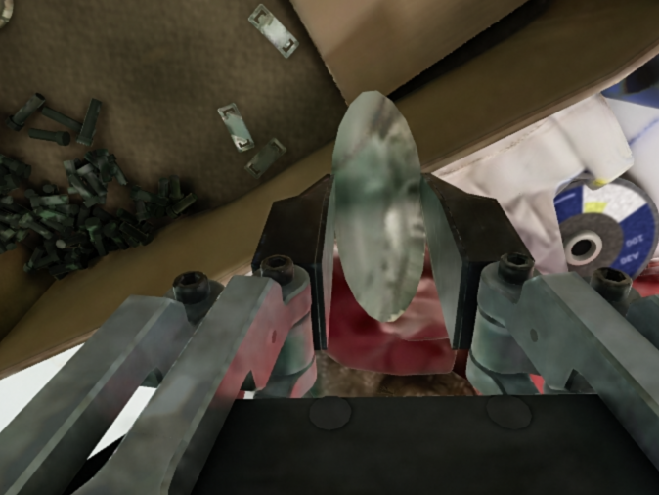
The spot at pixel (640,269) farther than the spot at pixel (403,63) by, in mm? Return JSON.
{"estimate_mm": 72}
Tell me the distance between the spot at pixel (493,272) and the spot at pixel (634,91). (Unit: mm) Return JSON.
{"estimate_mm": 231}
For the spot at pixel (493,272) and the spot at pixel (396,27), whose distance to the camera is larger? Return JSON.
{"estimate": "spot at pixel (396,27)"}
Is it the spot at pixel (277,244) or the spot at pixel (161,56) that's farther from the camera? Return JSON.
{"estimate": "spot at pixel (161,56)"}
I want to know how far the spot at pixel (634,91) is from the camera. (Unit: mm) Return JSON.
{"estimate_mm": 241}
